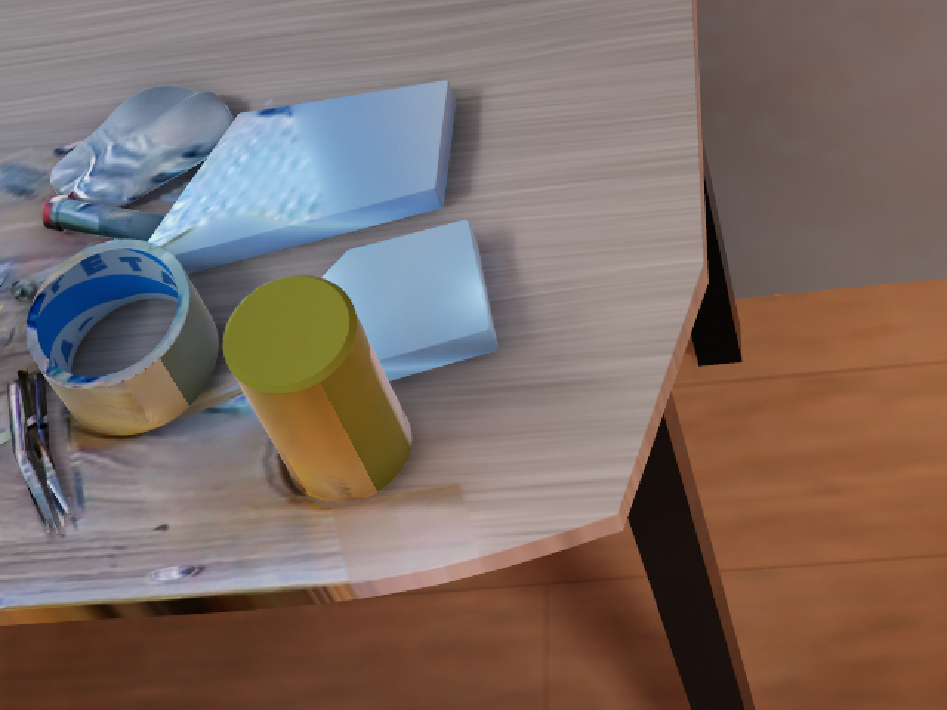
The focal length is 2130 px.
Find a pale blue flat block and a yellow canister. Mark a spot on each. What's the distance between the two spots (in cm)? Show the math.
Pale blue flat block: at (292, 176), depth ≈ 117.9 cm
Yellow canister: at (345, 444), depth ≈ 104.0 cm
Difference across the image ≈ 14.7 cm
Depth difference = 117.9 − 104.0 = 13.9 cm
Distance = √(difference across the image² + depth difference²) = √(14.7² + 13.9²) = 20.2 cm
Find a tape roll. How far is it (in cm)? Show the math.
Position in the image: (114, 404)
Opposite edges: (70, 257), (177, 417)
Size in the image = √((177 − 70)² + (417 − 257)²) = 192 px
True size ≈ 10.4 cm
Depth = focal length × true size / size in the image = 2130 × 10.4 / 192 = 115.4 cm
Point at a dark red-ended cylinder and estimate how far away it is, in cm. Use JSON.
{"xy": [136, 222], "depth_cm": 118.9}
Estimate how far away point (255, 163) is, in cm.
119.0
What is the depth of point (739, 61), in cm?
169.4
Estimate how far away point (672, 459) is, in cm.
128.0
